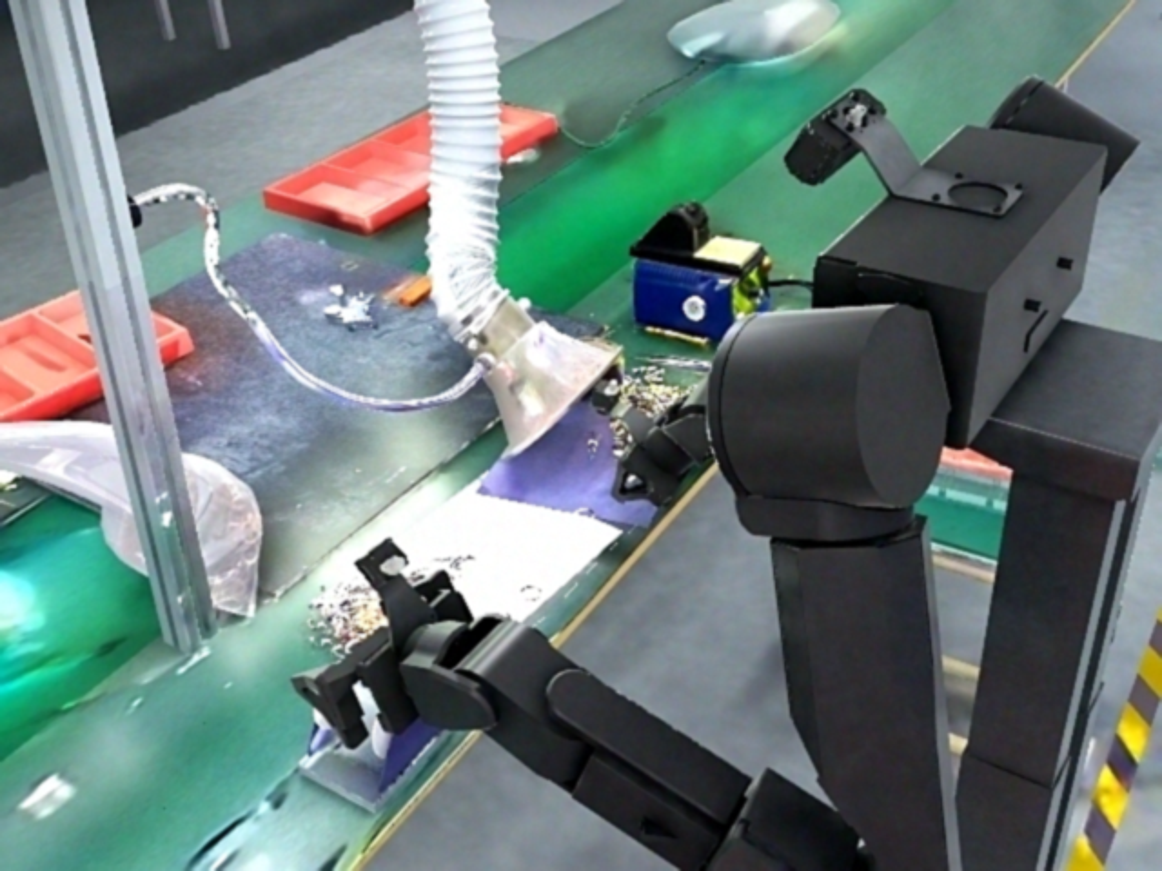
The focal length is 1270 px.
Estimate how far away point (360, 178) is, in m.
2.309
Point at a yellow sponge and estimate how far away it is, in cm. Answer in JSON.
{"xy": [723, 254], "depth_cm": 177.3}
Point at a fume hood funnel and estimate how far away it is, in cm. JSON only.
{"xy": [521, 365], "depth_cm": 149.9}
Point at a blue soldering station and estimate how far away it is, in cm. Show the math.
Pixel: (699, 311)
Edges: (634, 302), (769, 295)
Size in the image = sqrt((769 - 634)^2 + (302 - 295)^2) = 135 px
True size: about 19.7 cm
Depth = focal length * true size / size in the image = 1270 * 19.7 / 135 = 185.3 cm
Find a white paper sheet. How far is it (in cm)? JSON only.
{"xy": [536, 556], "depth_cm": 143.8}
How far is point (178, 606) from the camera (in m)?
1.305
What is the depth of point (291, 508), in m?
1.527
